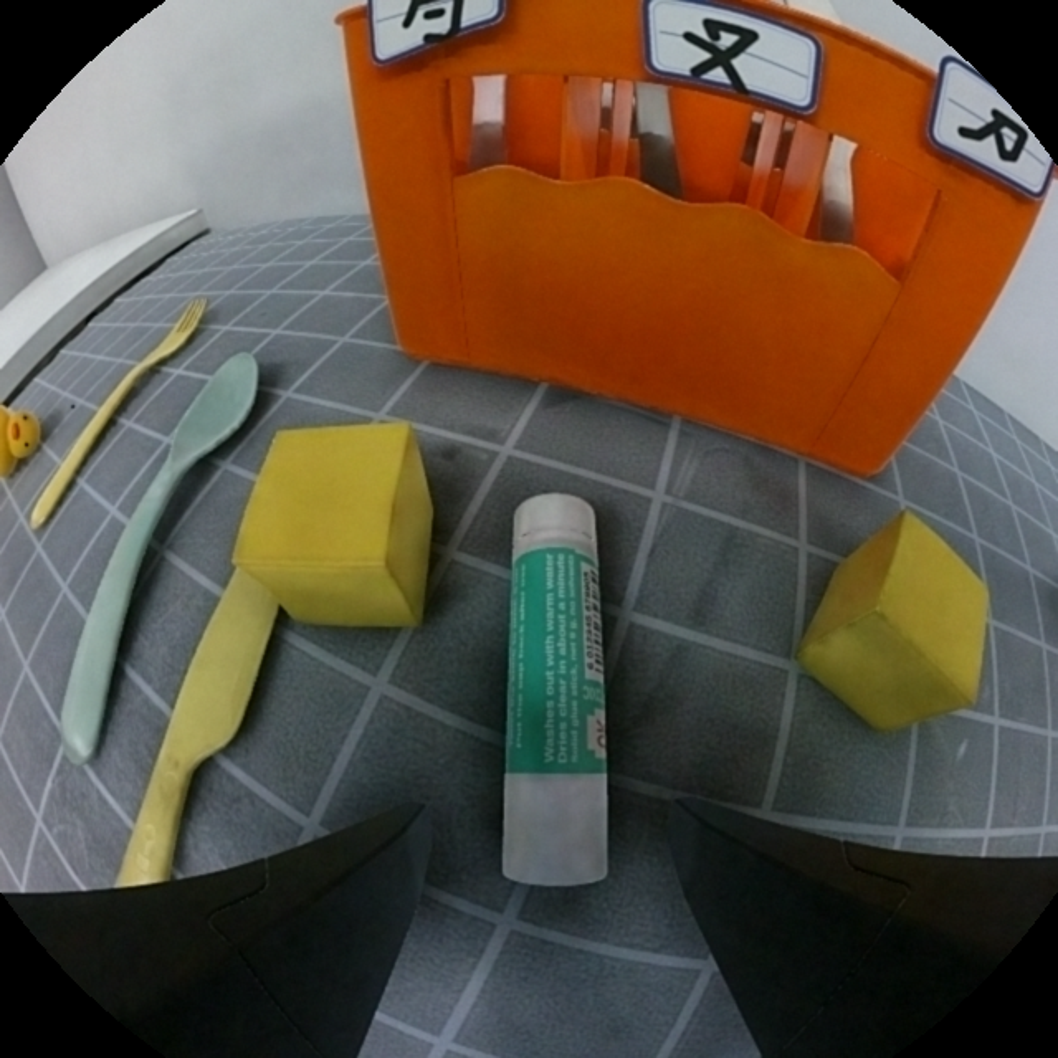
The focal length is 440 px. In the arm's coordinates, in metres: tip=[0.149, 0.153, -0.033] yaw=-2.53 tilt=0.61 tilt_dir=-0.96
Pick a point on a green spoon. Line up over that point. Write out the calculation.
Green spoon: pixel (238, 374)
Going straight down, the gripper lands at: (548, 815)
Error right in the picture ≈ -0.121 m
Error up in the picture ≈ 0.139 m
Picture right, in the arm's axes = (cos(yaw), sin(yaw)) = (cos(-2.53), sin(-2.53)) = (-0.819, -0.574)
Picture up, in the arm's axes = (-sin(yaw), cos(yaw)) = (0.574, -0.819)
Move = error right × picture right + error up × picture up = -0.121 × (-0.819, -0.574) + 0.139 × (0.574, -0.819) = (0.179, -0.044) m
New position = tip + move = (0.149, 0.153) + (0.179, -0.044) = (0.328, 0.109) m
Distance to move = √(0.179² + (-0.044)²) = 0.184 m
Lined up before the move (within 0.02 m)? 0.184 ≥ 0.02, so no
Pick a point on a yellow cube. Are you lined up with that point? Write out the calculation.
Yellow cube: pixel (352, 533)
Going straight down, the gripper lands at: (548, 815)
Error right in the picture ≈ -0.036 m
Error up in the picture ≈ 0.050 m
Picture right, in the arm's axes = (cos(yaw), sin(yaw)) = (cos(-2.53), sin(-2.53)) = (-0.819, -0.574)
Picture up, in the arm's axes = (-sin(yaw), cos(yaw)) = (0.574, -0.819)
Move = error right × picture right + error up × picture up = -0.036 × (-0.819, -0.574) + 0.050 × (0.574, -0.819) = (0.058, -0.020) m
New position = tip + move = (0.149, 0.153) + (0.058, -0.020) = (0.207, 0.133) m
Distance to move = √(0.058² + (-0.020)²) = 0.061 m
Lined up (within 0.02 m)? 0.061 ≥ 0.02, so no
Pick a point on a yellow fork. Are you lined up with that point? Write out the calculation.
Yellow fork: pixel (43, 506)
Going straight down, the gripper lands at: (548, 815)
Error right in the picture ≈ -0.234 m
Error up in the picture ≈ 0.080 m
Picture right, in the arm's axes = (cos(yaw), sin(yaw)) = (cos(-2.53), sin(-2.53)) = (-0.819, -0.574)
Picture up, in the arm's axes = (-sin(yaw), cos(yaw)) = (0.574, -0.819)
Move = error right × picture right + error up × picture up = -0.234 × (-0.819, -0.574) + 0.080 × (0.574, -0.819) = (0.238, 0.069) m
New position = tip + move = (0.149, 0.153) + (0.238, 0.069) = (0.387, 0.222) m
Distance to move = √(0.238² + 0.069²) = 0.248 m
Lined up (within 0.02 m)? 0.248 ≥ 0.02, so no
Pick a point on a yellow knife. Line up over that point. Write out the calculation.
Yellow knife: pixel (233, 630)
Going straight down, the gripper lands at: (548, 815)
Error right in the picture ≈ -0.080 m
Error up in the picture ≈ 0.037 m
Picture right, in the arm's axes = (cos(yaw), sin(yaw)) = (cos(-2.53), sin(-2.53)) = (-0.819, -0.574)
Picture up, in the arm's axes = (-sin(yaw), cos(yaw)) = (0.574, -0.819)
Move = error right × picture right + error up × picture up = -0.080 × (-0.819, -0.574) + 0.037 × (0.574, -0.819) = (0.087, 0.016) m
New position = tip + move = (0.149, 0.153) + (0.087, 0.016) = (0.236, 0.169) m
Distance to move = √(0.087² + 0.016²) = 0.088 m
Lined up before the move (within 0.02 m)? 0.088 ≥ 0.02, so no
